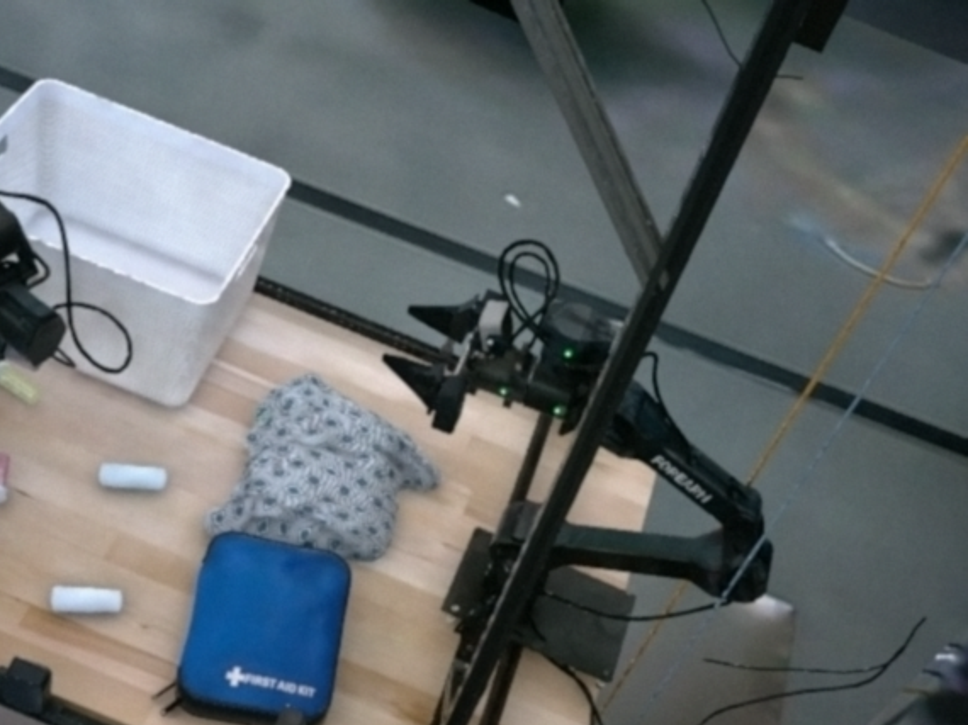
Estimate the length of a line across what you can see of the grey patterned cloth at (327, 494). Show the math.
Physical size ≈ 22.1 cm
Edges: (248, 444), (393, 537)
Size in pixels = √((393 − 248)² + (537 − 444)²) = 172 px
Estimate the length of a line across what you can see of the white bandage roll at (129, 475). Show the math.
Physical size ≈ 8.2 cm
Edges: (98, 474), (166, 478)
Size in pixels = √((166 − 98)² + (478 − 474)²) = 68 px
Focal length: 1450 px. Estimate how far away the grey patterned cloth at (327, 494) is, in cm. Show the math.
Depth = focal length × physical size ÷ size in pixels = 1450 × 22.1 ÷ 172 = 186.3 cm
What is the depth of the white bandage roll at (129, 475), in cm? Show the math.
Depth = focal length × physical size ÷ size in pixels = 1450 × 8.2 ÷ 68 = 174.9 cm
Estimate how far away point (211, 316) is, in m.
1.778
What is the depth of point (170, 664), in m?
1.649
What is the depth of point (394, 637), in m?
1.749
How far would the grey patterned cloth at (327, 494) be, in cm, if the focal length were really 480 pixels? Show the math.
Depth = focal length × physical size ÷ size in pixels = 480 × 22.1 ÷ 172 = 61.7 cm
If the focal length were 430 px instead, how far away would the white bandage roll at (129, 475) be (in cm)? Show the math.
Depth = focal length × physical size ÷ size in pixels = 430 × 8.2 ÷ 68 = 51.9 cm
